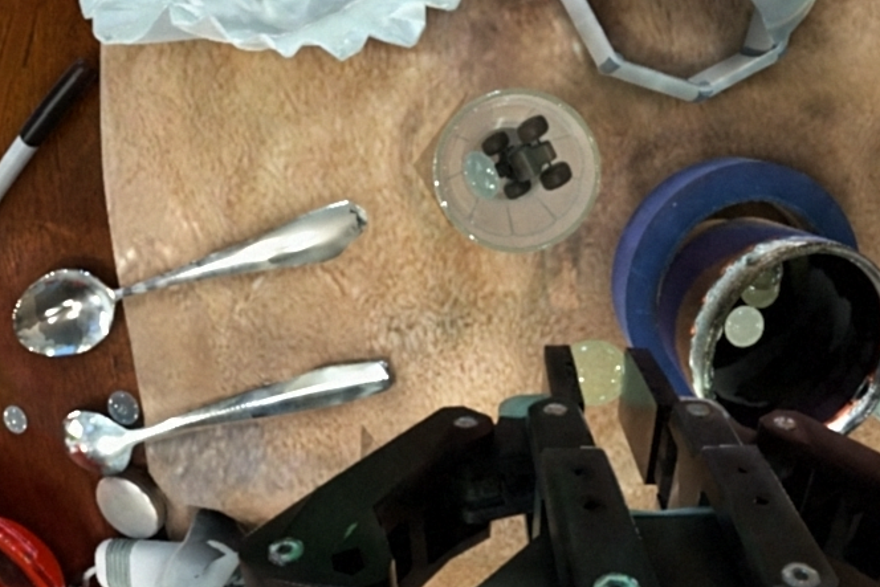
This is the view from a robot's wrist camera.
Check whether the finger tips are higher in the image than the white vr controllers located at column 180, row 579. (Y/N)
Y
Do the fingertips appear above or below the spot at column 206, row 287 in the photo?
below
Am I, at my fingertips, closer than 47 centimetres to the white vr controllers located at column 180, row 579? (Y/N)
Y
